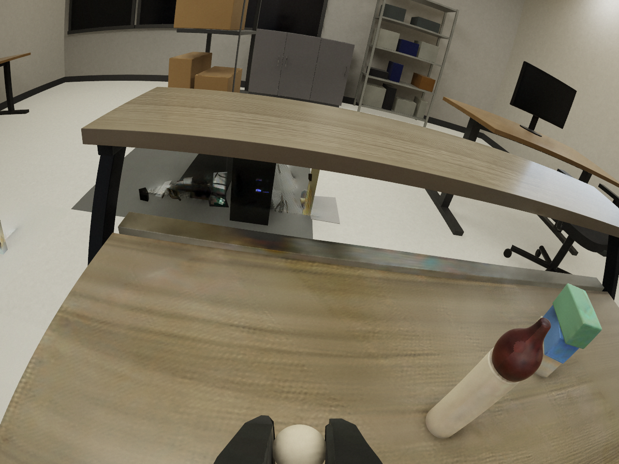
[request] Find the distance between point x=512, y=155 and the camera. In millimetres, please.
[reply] 429 millimetres
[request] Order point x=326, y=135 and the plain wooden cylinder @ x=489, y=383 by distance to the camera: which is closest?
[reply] the plain wooden cylinder @ x=489, y=383
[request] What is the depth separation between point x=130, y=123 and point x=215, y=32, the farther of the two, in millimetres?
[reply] 958 millimetres
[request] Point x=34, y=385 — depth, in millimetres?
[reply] 163 millimetres
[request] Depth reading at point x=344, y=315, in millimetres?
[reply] 295 millimetres
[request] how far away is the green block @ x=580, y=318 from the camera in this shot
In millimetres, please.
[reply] 211 millimetres
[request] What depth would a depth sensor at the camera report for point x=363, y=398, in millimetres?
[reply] 226 millimetres
